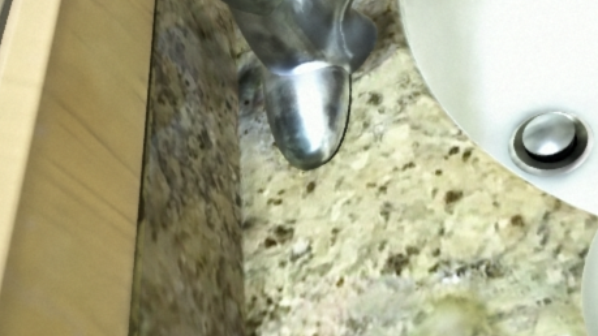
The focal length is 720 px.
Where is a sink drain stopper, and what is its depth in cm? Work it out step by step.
Pixel: (536, 138)
Endpoints: (522, 136), (574, 136)
Span in pixels = 574 - 522 = 52 px
Actual span: about 3.6 cm
Distance from the camera = focal length * actual span / span in pixels = 720 * 3.6 / 52 = 49.8 cm
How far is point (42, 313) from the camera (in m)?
0.214
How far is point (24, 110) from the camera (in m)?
0.242
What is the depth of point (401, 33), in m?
0.401
